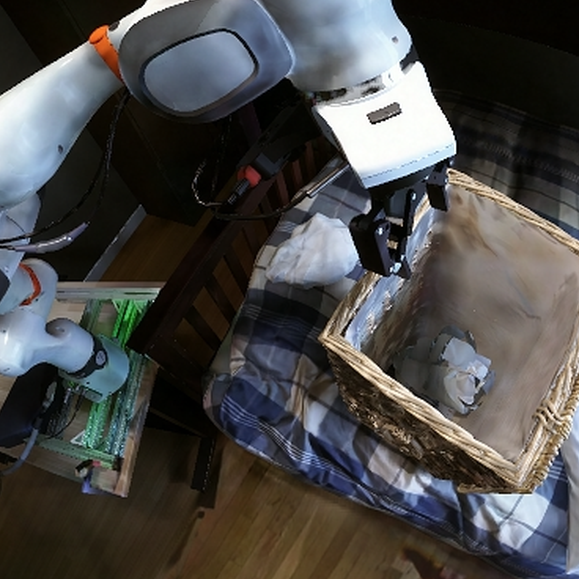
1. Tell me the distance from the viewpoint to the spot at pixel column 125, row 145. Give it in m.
The spot at pixel column 125, row 145 is at a depth of 1.78 m.
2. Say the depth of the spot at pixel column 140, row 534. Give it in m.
The spot at pixel column 140, row 534 is at a depth of 1.42 m.
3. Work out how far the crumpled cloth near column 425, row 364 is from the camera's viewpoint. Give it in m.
Measured from the camera, the crumpled cloth near column 425, row 364 is 0.82 m away.
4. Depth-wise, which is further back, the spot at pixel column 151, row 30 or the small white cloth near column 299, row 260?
Out of the spot at pixel column 151, row 30 and the small white cloth near column 299, row 260, the one further from the camera is the small white cloth near column 299, row 260.
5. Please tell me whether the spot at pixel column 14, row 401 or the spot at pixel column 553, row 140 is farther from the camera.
Of the spot at pixel column 14, row 401 and the spot at pixel column 553, row 140, the one with the larger depth is the spot at pixel column 553, row 140.
